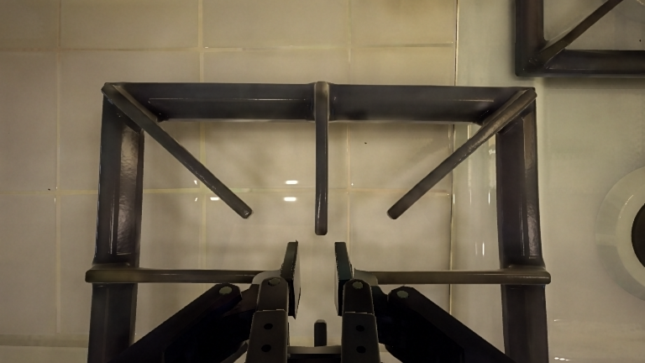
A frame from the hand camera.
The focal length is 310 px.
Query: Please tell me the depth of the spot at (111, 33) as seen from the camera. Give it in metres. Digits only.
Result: 0.238
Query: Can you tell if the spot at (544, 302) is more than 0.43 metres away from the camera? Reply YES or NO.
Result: NO.
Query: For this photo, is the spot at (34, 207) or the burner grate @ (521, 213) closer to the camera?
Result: burner grate @ (521, 213)
